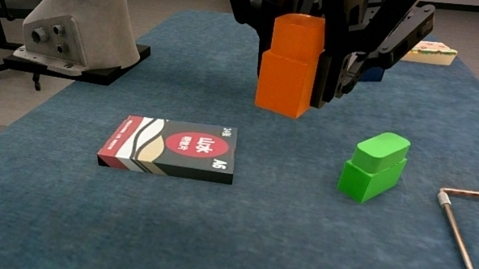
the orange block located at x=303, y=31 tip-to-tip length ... 6.1 cm
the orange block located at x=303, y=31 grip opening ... 3.4 cm
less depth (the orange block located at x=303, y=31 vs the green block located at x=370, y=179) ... the orange block
